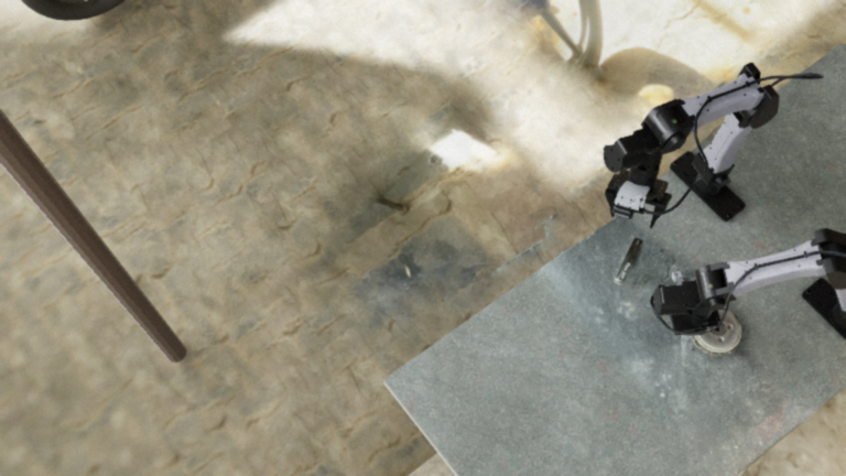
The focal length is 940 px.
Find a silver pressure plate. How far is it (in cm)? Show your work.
Pixel: (731, 328)
Opposite edges: (706, 349), (739, 322)
Apparent span = sqrt((739 - 706)**2 + (349 - 322)**2) = 43 px
Real span ~ 10.1 cm
Depth = focal length * real span / apparent span = 940 * 10.1 / 43 = 220.8 cm
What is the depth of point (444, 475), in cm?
231.1
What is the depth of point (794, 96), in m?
2.442
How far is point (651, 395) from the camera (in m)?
2.116
